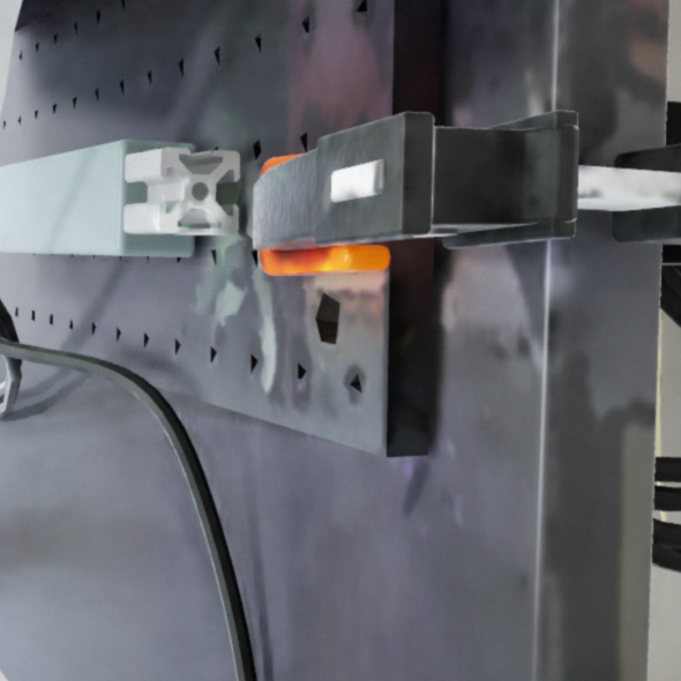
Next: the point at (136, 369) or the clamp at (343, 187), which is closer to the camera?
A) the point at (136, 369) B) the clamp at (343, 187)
B

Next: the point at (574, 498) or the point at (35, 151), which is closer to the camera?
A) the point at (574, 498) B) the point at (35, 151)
A

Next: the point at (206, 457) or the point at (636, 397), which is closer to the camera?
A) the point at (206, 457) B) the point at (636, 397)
B

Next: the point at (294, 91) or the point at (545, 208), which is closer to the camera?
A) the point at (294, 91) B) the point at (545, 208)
B

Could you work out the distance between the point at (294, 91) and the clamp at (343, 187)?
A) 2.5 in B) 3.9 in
B

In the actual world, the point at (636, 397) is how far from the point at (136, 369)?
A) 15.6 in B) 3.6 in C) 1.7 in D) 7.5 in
D

